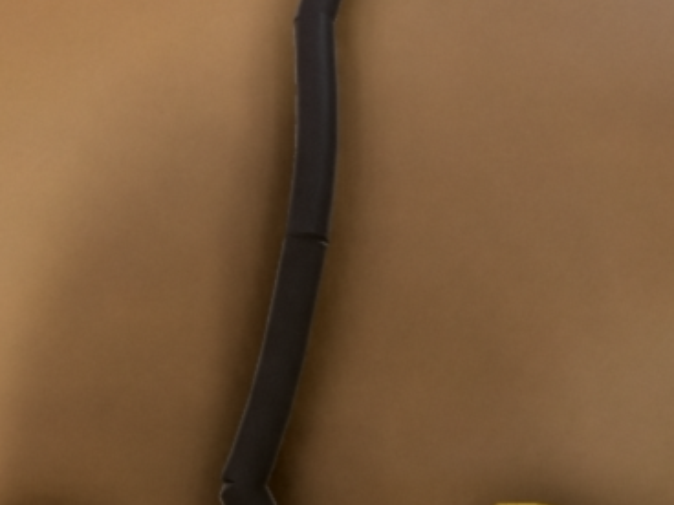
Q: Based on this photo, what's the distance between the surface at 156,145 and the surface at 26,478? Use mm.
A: They're about 52 mm apart.
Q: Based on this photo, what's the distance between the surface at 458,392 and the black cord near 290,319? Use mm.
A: They're about 27 mm apart.
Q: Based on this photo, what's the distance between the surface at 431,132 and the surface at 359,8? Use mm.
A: They're about 24 mm apart.
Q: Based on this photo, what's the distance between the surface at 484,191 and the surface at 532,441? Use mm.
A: They're about 37 mm apart.
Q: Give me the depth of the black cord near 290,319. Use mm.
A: Around 101 mm.
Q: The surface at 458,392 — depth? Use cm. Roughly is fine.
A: It's roughly 11 cm from the lens.
